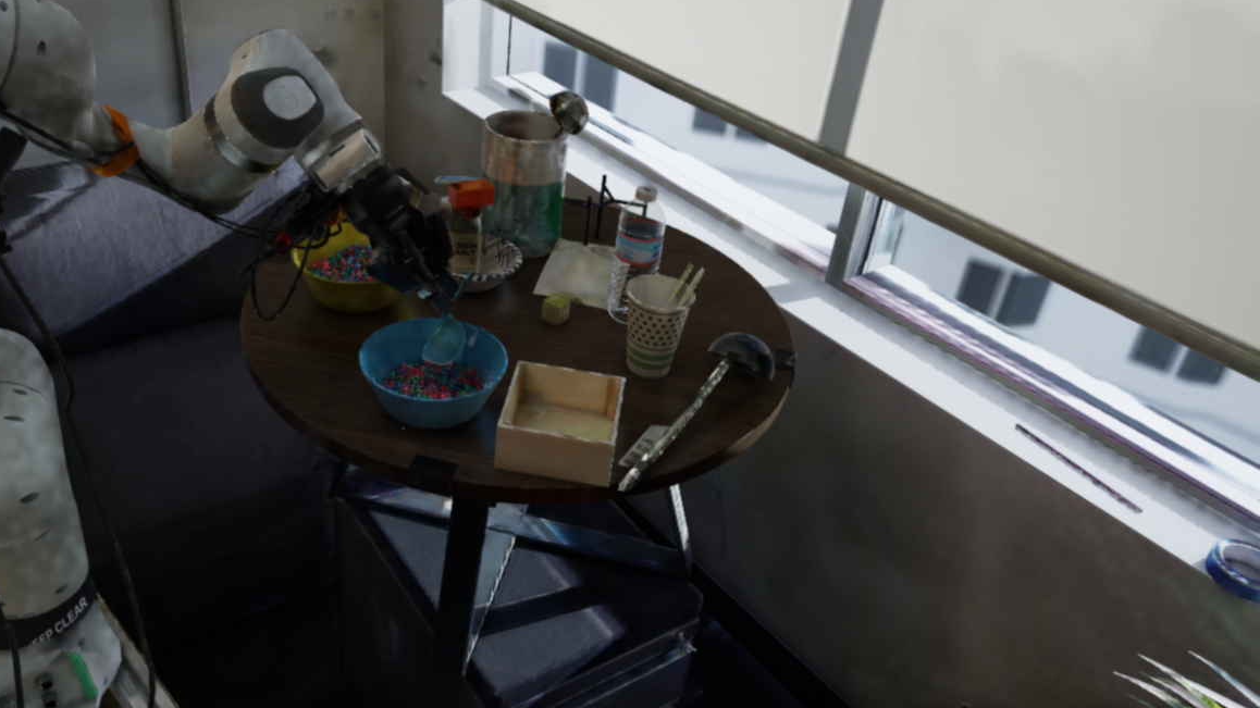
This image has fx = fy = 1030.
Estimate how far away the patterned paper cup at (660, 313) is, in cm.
134.3
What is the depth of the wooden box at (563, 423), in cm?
114.3
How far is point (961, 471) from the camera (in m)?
1.695
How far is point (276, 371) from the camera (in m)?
1.292
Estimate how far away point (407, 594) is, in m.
1.626
